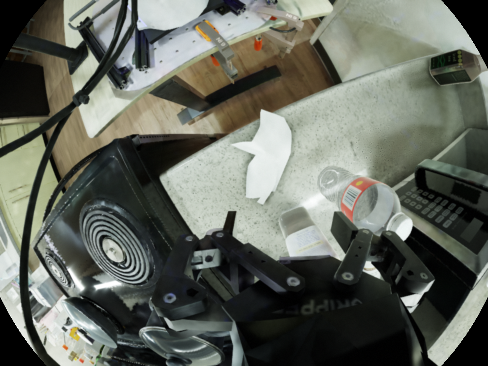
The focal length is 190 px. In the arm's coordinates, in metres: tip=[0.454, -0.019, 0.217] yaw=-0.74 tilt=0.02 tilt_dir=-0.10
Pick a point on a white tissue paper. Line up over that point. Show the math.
White tissue paper: pixel (276, 147)
Where the gripper would land: (268, 178)
Gap right in the image ≈ 0.012 m
Gap up in the image ≈ 0.053 m
Image right, in the arm's axes = (cos(yaw), sin(yaw)) = (cos(-0.74), sin(-0.74)) = (0.738, -0.674)
Image up, in the arm's axes = (-sin(yaw), cos(yaw)) = (0.674, 0.738)
Move = gap right × image right + gap up × image up = 0.012 × (0.738, -0.674) + 0.053 × (0.674, 0.738) = (0.045, 0.031) m
New position = tip + move = (0.454, -0.019) + (0.045, 0.031) = (0.499, 0.012) m
Distance to move = √(0.045² + 0.031²) = 0.055 m
Lined up to begin with (within 0.02 m)? 0.055 ≥ 0.02, so no
